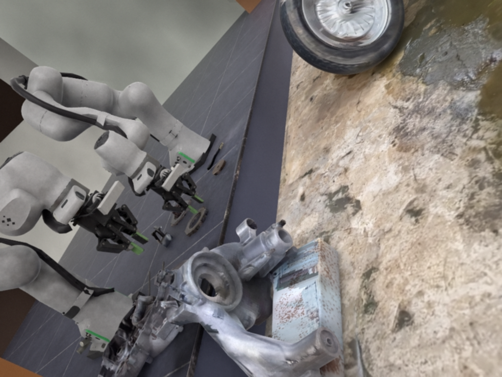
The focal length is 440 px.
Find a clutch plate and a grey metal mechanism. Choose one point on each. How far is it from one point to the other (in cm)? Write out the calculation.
Clutch plate: at (188, 230), depth ≈ 135.8 cm
Grey metal mechanism: at (166, 241), depth ≈ 146.9 cm
Gap in the image plane ≈ 10.1 cm
Depth gap = 146.9 - 135.8 = 11.1 cm
Straight-line distance = √(gap in the image plane² + depth gap²) = √(10.1² + 11.1²) = 15.0 cm
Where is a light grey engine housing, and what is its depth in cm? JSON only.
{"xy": [248, 259], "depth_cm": 99.3}
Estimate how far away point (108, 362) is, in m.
1.10
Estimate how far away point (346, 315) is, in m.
0.88
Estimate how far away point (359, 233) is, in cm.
100.9
